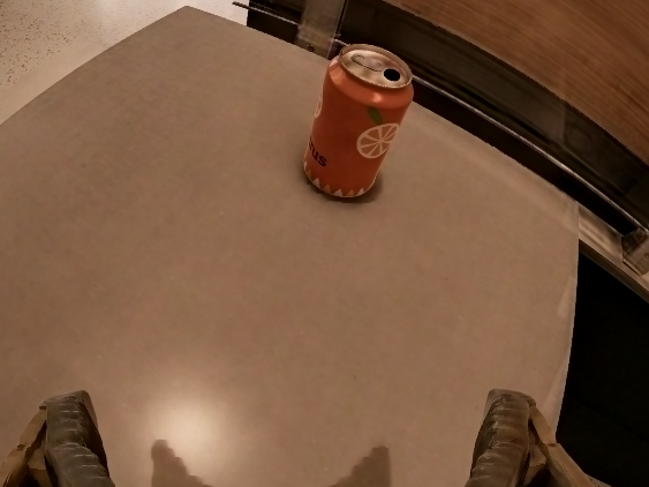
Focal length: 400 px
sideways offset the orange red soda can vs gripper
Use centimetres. In the left-right direction, the orange red soda can is displaced from the claw by 4.6 cm to the right.
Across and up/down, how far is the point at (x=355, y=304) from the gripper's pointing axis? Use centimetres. The in-plane displacement from the gripper axis to the point at (x=355, y=304) amounts to 4.9 cm to the right and 1.0 cm down.
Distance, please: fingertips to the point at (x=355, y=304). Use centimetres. Right now, the point at (x=355, y=304) is 17.1 cm from the gripper tips.
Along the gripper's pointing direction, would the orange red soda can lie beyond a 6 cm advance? yes
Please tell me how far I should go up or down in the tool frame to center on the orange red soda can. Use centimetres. In the gripper frame, the vertical correction needed to align with the orange red soda can is 12.7 cm up.
